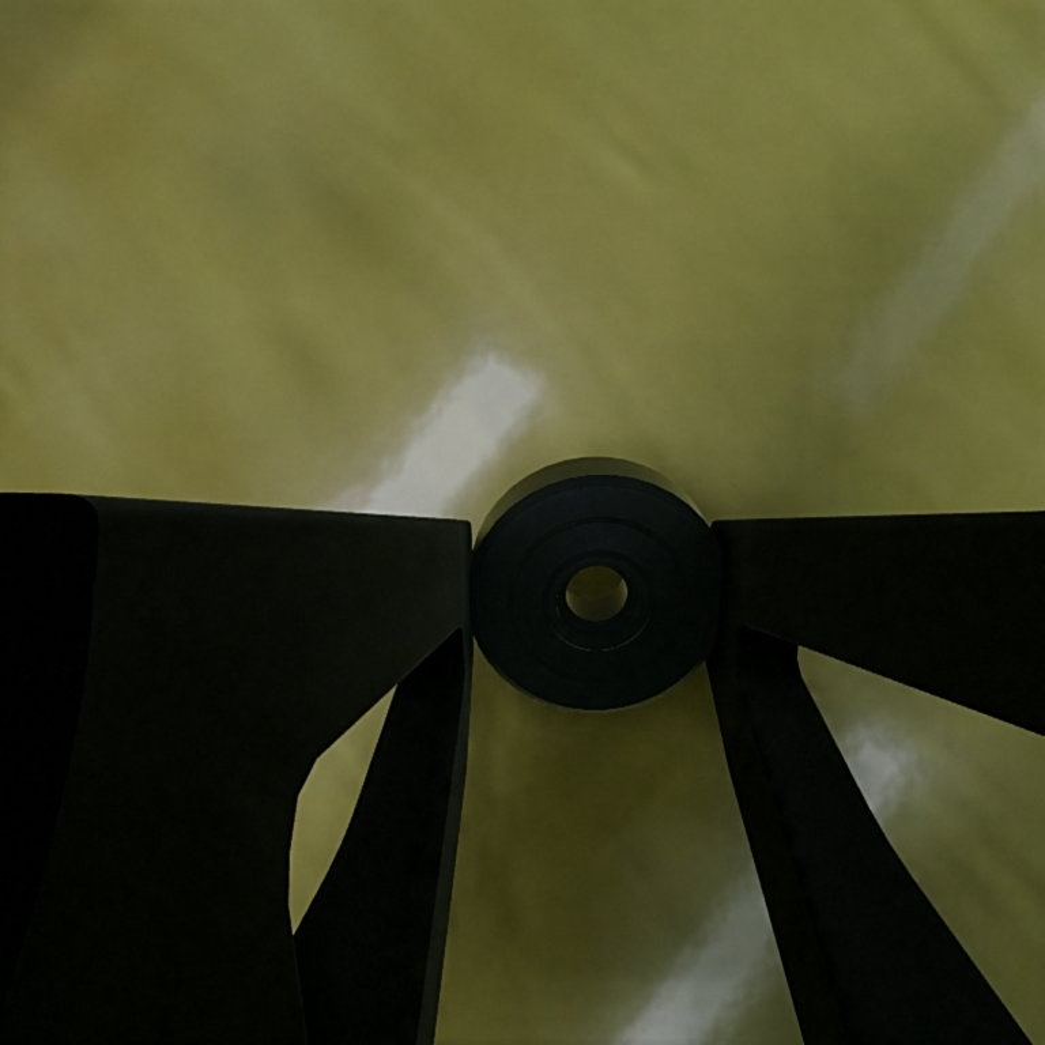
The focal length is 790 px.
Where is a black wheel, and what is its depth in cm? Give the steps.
Location: (516, 640)
Edges: (595, 457), (595, 712)
Apparent size = 712 - 457 = 255 px
True size ~ 2.8 cm
Depth = focal length * true size / apparent size = 790 * 2.8 / 255 = 8.7 cm
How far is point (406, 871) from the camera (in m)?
0.061
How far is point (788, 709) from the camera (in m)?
0.072
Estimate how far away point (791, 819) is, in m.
0.065
